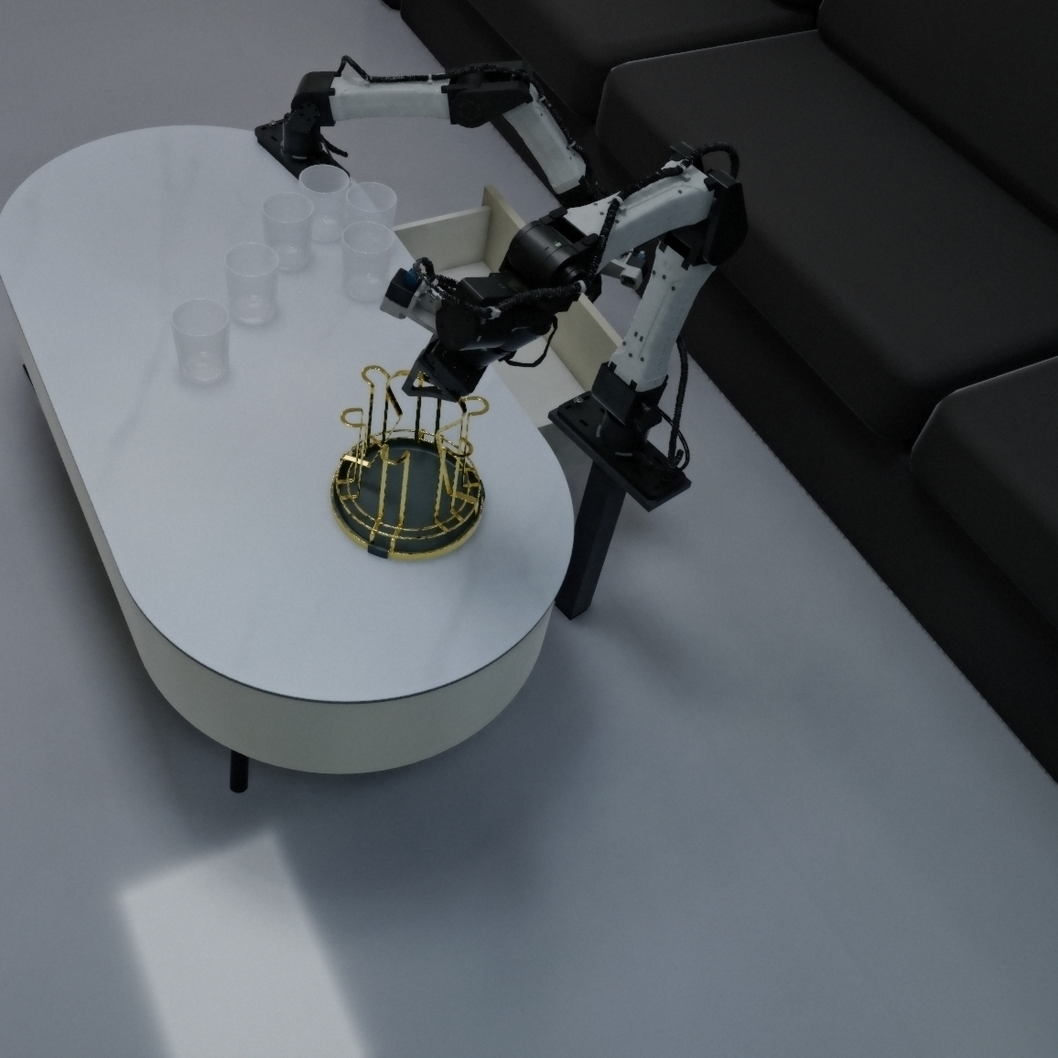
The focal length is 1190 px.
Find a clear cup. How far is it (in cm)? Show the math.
Location: (362, 253)
Opposite edges: (367, 221), (367, 301)
Size in the image = 301 - 221 = 80 px
True size ≈ 11.9 cm
Depth = focal length × true size / size in the image = 1190 × 11.9 / 80 = 177.0 cm
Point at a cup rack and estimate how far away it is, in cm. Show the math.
Location: (433, 502)
Opposite edges: (342, 456), (478, 475)
Size in the image = √((478 - 342)² + (475 - 456)²) = 137 px
True size ≈ 18.4 cm
Depth = focal length × true size / size in the image = 1190 × 18.4 / 137 = 159.8 cm
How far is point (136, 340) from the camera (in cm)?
170.8
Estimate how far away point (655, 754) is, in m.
1.783
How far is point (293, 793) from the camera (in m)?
1.678
